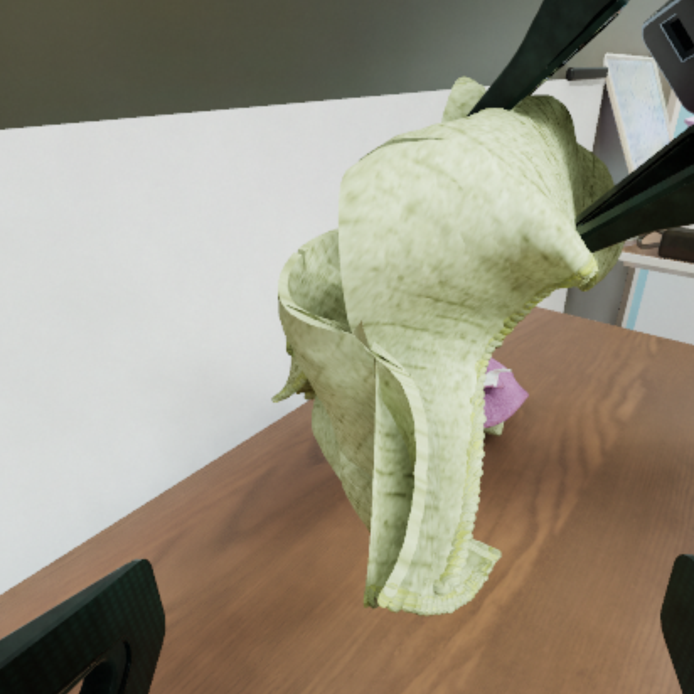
Do you think the spot at pixel (152, 112) or the light green cloth located at (416, 229) is closer to the camera?
=> The light green cloth located at (416, 229), I think.
Of the spot at pixel (209, 352) and the dark case located at (691, 251), which lies nearer to the camera?
=> Should be the spot at pixel (209, 352).
Quick one: the spot at pixel (610, 556) or the spot at pixel (420, 351), which is farther out from the camera?
=> Farther: the spot at pixel (610, 556)
From the camera's point of view, which is nearer: the spot at pixel (76, 344) or the spot at pixel (593, 639)?
=> That's the spot at pixel (593, 639).
Kindly provide the distance between the light green cloth located at (416, 229) and the spot at pixel (152, 112).
=> 41.8 centimetres or so.
how far away is the spot at pixel (61, 302) from the camera in this shot
=> 44.3 centimetres or so.
Estimate the true distance between the spot at pixel (420, 351) and the dark case located at (691, 251).
=> 123.8 centimetres
